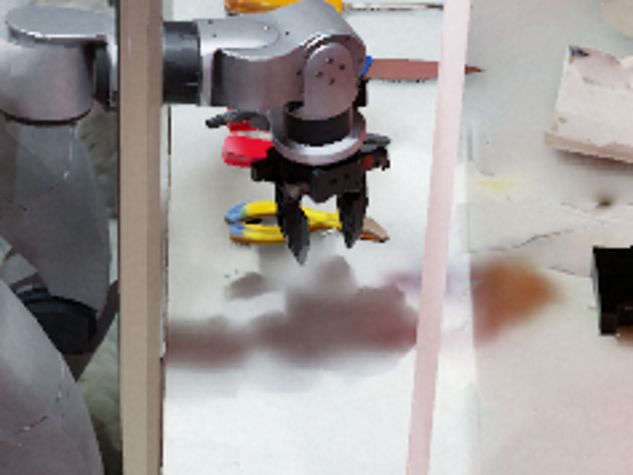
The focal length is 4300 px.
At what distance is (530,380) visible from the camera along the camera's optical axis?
10.278ft

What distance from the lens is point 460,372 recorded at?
3.135 metres

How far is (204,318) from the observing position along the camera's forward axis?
3159 mm

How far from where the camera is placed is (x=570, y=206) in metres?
3.241

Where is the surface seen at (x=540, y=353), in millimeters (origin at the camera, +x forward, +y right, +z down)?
(3149, 164, 85)

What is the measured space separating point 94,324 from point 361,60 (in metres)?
0.877

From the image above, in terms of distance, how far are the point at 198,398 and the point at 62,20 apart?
13.63 inches

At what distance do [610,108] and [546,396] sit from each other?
28.1cm

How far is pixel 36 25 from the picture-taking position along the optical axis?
2.894m

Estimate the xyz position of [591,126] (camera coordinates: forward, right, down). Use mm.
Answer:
(3289, 211, -85)

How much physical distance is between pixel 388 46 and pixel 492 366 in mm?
323

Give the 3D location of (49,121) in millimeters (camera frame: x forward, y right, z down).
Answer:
(2908, -180, -78)

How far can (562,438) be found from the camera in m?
3.099

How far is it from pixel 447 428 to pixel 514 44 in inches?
15.05

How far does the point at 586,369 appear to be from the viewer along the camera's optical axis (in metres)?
3.141

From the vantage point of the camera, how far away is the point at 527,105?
330.5 cm

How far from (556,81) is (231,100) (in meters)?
0.467

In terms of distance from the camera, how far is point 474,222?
10.588ft
